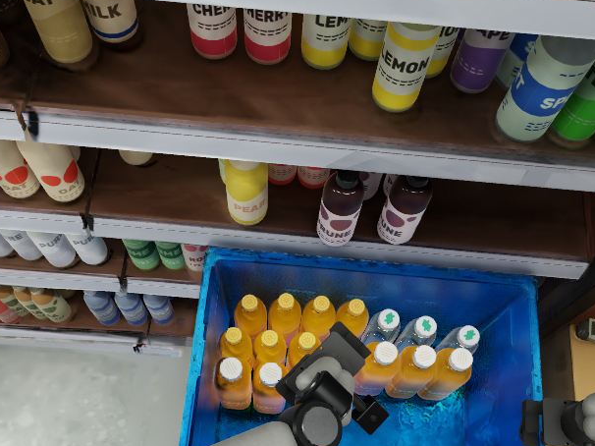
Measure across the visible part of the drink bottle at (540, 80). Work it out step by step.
True span ≈ 6.7 cm
Endpoints: (520, 68), (569, 97)
Span in the image = √((569 - 520)² + (97 - 68)²) = 57 px
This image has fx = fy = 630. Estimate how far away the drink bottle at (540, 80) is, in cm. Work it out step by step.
Distance from the camera = focal length · true span / span in the image = 630 · 6.7 / 57 = 74.1 cm
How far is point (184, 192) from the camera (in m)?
1.132
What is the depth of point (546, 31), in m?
0.590
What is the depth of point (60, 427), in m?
1.740
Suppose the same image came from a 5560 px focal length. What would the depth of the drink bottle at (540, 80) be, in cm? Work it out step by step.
Distance from the camera = focal length · true span / span in the image = 5560 · 6.7 / 57 = 653.5 cm
